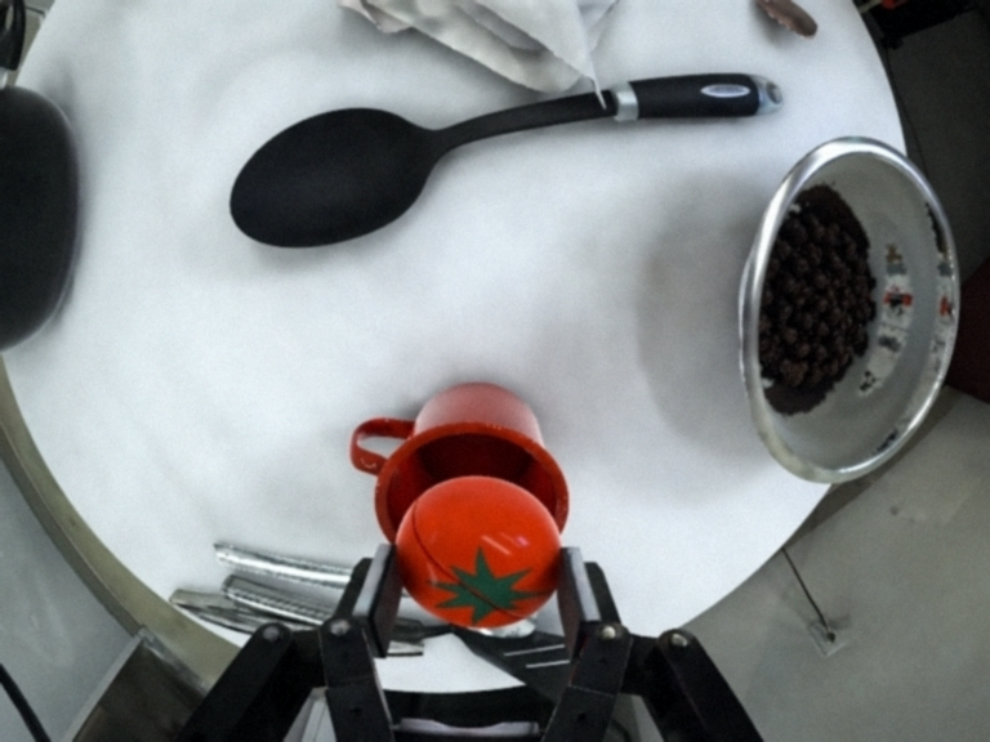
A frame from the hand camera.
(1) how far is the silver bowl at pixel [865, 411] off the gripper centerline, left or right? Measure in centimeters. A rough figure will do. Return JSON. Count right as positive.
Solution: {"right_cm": 26}
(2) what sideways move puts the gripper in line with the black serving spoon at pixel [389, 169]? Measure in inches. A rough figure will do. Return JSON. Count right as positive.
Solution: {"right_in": -2}
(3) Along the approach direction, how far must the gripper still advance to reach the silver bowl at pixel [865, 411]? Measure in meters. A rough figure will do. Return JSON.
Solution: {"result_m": 0.08}
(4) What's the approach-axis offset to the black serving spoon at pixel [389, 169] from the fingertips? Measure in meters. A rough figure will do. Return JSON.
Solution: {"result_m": 0.12}
